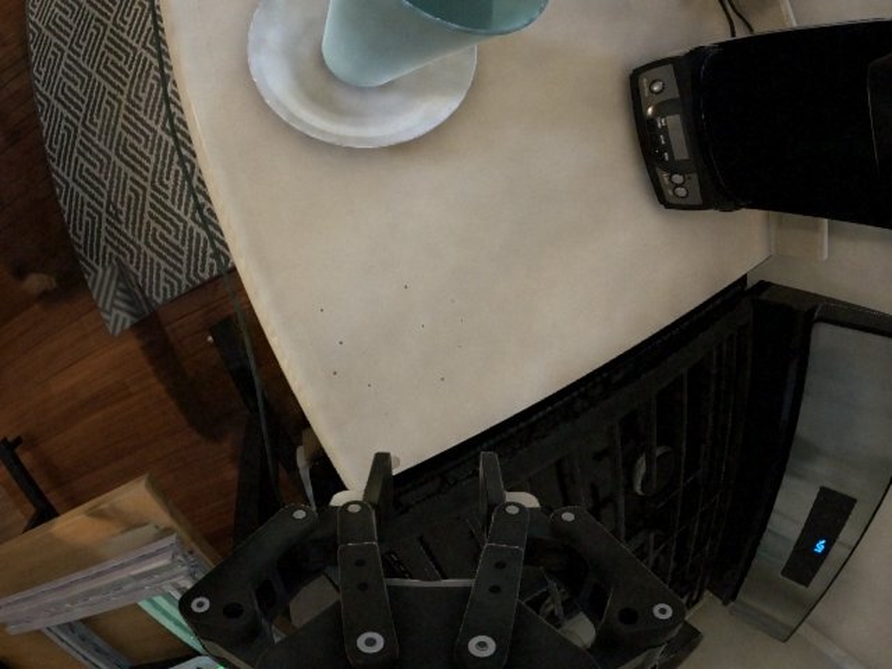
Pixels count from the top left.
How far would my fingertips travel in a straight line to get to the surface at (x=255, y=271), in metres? 0.161 metres
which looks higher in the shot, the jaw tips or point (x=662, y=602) the jaw tips
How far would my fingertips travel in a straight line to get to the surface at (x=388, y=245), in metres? 0.149 metres
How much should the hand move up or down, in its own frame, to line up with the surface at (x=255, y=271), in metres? up by 0.080 metres
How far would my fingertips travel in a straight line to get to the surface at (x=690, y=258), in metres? 0.361 metres
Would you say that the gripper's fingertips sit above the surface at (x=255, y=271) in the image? no
